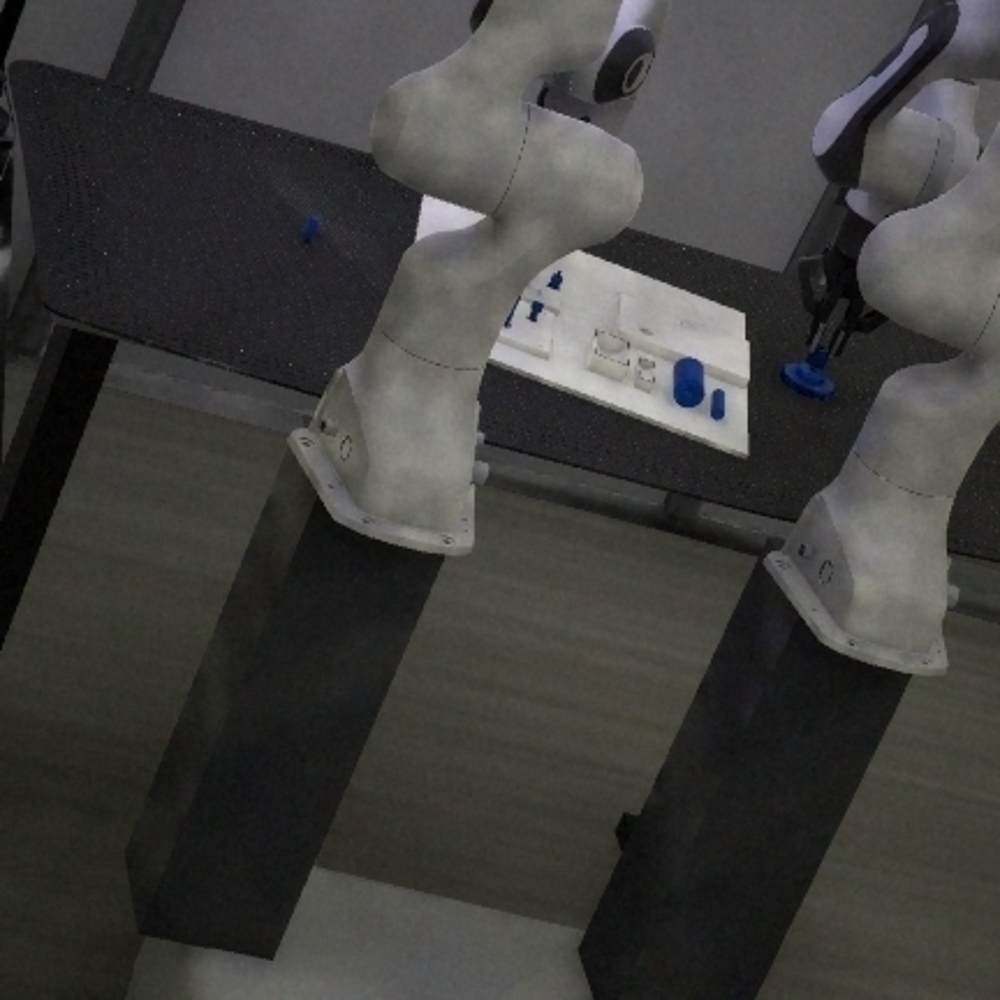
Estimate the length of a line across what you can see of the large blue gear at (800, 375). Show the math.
Real span ≈ 6.2 cm
Edge pixels: (782, 367), (833, 392)
Span in pixels = √((833 - 782)² + (392 - 367)²) = 57 px
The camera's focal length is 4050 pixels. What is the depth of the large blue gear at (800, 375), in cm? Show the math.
Depth = focal length × real span / span in pixels = 4050 × 6.2 / 57 = 440.5 cm
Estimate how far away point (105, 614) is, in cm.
497.2
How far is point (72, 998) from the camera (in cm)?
422.2
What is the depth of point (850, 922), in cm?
501.1
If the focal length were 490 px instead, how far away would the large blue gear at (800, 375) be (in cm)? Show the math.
Depth = focal length × real span / span in pixels = 490 × 6.2 / 57 = 53.3 cm
